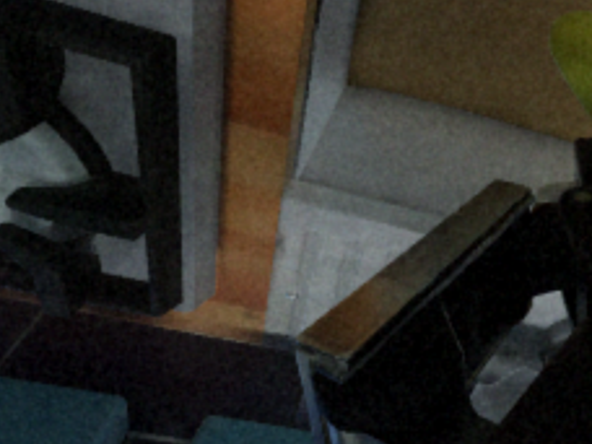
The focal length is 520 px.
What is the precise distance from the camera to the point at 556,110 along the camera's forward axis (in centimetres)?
25.8

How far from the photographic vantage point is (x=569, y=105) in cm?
25.1

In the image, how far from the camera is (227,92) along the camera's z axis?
20.0 cm

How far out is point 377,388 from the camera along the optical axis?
80mm

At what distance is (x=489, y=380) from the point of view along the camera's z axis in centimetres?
29.8

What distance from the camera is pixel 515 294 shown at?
11.3cm

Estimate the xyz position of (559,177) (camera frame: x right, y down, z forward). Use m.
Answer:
(0.142, -0.020, 0.257)

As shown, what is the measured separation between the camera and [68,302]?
0.261 m

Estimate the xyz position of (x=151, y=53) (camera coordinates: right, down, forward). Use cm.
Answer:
(-3.6, -4.9, 16.9)

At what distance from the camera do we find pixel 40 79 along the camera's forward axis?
7.31 inches

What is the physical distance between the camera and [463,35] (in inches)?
9.54
